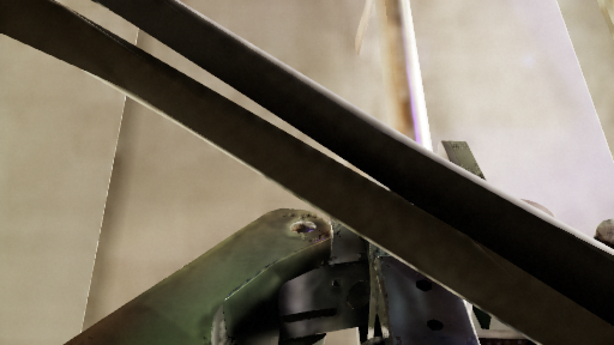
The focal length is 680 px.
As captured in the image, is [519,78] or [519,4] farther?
[519,4]

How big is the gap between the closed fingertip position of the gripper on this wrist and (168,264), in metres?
0.069

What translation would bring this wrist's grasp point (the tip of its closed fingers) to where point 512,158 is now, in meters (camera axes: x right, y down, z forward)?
(0.039, -0.005, 0.044)

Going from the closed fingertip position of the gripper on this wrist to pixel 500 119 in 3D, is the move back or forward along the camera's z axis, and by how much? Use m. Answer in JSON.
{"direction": "forward", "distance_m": 0.053}

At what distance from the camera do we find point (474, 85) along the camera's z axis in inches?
9.23

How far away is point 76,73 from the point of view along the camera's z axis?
35.5 centimetres

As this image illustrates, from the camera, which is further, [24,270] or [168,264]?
[24,270]

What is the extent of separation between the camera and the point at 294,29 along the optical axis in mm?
242

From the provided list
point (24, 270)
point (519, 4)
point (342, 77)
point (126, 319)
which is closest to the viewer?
point (126, 319)

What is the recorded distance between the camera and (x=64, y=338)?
0.890 ft

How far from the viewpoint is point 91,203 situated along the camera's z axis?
0.310 meters

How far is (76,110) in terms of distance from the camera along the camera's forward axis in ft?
1.117

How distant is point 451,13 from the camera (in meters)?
0.256

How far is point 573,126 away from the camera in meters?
0.228

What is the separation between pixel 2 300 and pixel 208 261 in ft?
0.668

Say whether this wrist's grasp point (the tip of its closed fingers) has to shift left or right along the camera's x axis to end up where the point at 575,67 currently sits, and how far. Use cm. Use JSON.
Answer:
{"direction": "right", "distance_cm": 7.0}

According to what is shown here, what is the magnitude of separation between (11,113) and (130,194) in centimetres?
17.4

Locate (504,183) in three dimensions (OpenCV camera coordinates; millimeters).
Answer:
(61, 4, 210)

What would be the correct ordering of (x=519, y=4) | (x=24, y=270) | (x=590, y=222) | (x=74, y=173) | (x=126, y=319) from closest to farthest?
1. (x=126, y=319)
2. (x=590, y=222)
3. (x=519, y=4)
4. (x=24, y=270)
5. (x=74, y=173)

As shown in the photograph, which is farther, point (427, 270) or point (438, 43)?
point (438, 43)

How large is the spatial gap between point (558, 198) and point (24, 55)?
28.0cm

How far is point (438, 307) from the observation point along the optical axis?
9.4cm

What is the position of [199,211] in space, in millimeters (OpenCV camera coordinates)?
(-31, 11, 193)

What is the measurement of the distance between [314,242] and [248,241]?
0.037 feet

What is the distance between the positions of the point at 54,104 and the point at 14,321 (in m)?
0.117

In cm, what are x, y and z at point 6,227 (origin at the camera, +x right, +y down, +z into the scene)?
(-13.2, 2.4, 29.8)

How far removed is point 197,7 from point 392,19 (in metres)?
0.081
